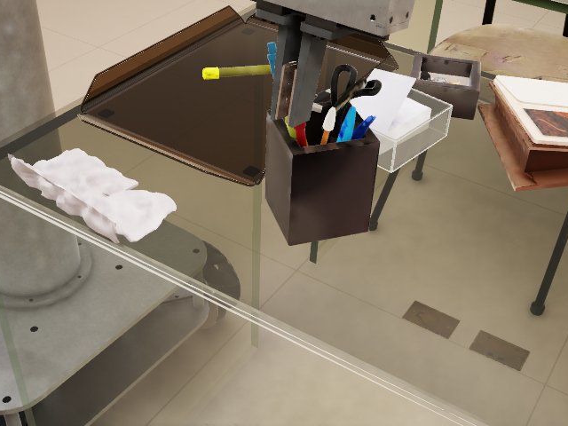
viewer distance to the clear note holder seen at (x=408, y=142): 78.6 cm
the yellow highlighter seen at (x=222, y=74) distance to camera: 92.2 cm
camera depth of the black scissors seen at (x=338, y=104): 67.7 cm
depth to the desk calendar seen at (x=558, y=126): 77.9 cm
which farther the white crumpled sheet seen at (x=94, y=187) vs the surface at (x=487, y=117): the surface at (x=487, y=117)
the surface at (x=19, y=25) to the surface at (x=138, y=228) depth separation: 31.4 cm
the surface at (x=552, y=44) range from camera: 173.0 cm
point-to-point distance the yellow highlighter seen at (x=222, y=74)–the desk calendar seen at (x=558, y=126): 39.5 cm
